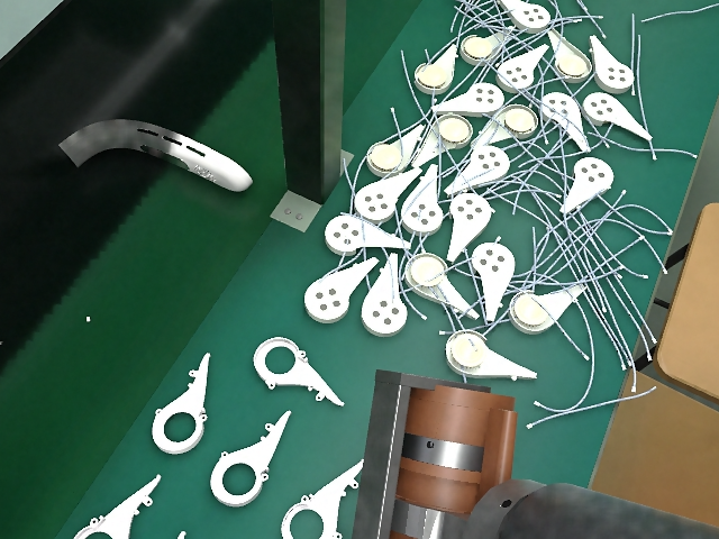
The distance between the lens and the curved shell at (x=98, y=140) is 75.8 centimetres.
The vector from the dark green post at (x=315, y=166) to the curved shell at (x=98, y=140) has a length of 25.2 centimetres.
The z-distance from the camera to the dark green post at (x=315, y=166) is 69.1 centimetres.
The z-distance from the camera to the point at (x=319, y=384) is 65.1 centimetres.
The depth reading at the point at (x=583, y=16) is 90.1 centimetres.
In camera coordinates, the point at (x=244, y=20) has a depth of 90.4 centimetres.
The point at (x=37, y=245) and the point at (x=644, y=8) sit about 80.7 centimetres from each other.
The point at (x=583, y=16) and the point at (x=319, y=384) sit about 59.9 centimetres from each other.
